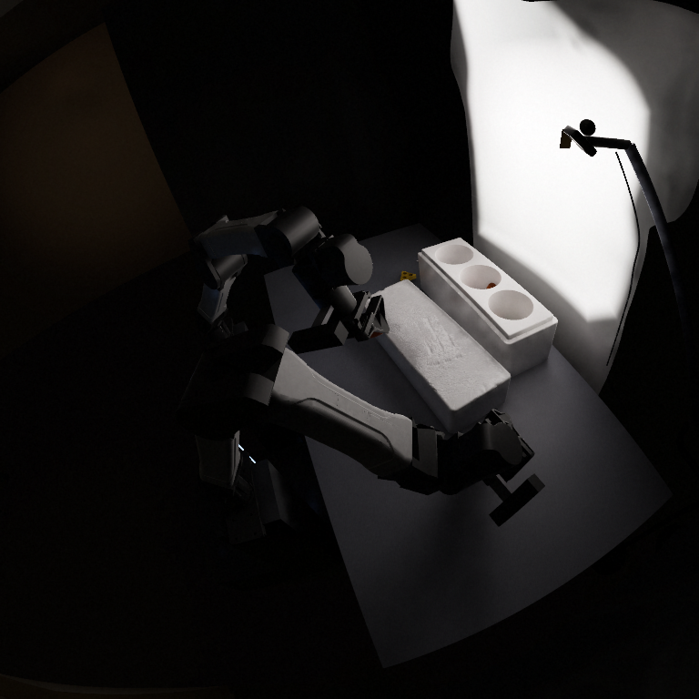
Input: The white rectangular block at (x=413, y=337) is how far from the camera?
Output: About 74.5 cm.
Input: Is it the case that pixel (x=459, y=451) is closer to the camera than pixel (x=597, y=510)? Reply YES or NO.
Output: YES
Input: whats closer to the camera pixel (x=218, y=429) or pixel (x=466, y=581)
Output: Closer: pixel (x=218, y=429)
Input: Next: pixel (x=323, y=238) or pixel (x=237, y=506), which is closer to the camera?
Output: pixel (x=323, y=238)
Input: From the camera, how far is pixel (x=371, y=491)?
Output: It's about 60.0 cm away.
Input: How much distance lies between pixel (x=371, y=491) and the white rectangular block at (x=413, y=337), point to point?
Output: Roughly 33.3 cm in a straight line.
